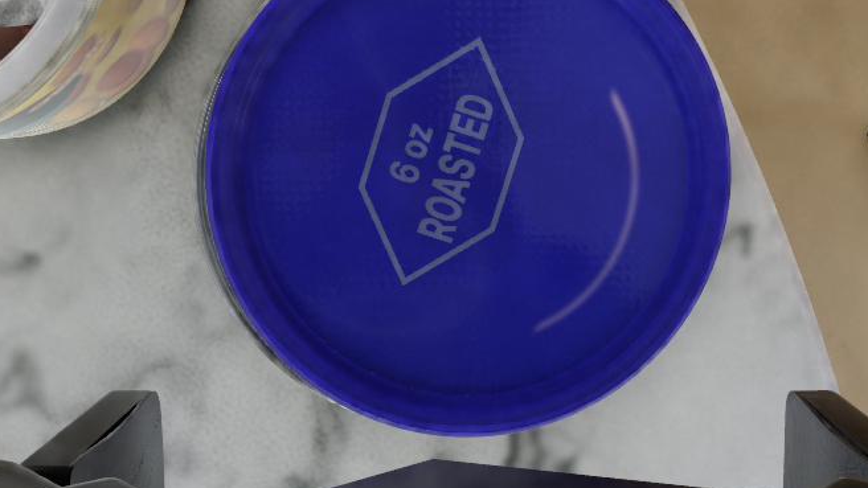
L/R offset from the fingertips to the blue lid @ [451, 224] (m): 0.003 to the left
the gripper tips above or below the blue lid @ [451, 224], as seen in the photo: below
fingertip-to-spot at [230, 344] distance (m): 0.102
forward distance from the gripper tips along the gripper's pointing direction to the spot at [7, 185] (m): 0.087
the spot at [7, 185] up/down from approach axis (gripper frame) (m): 0.030 up
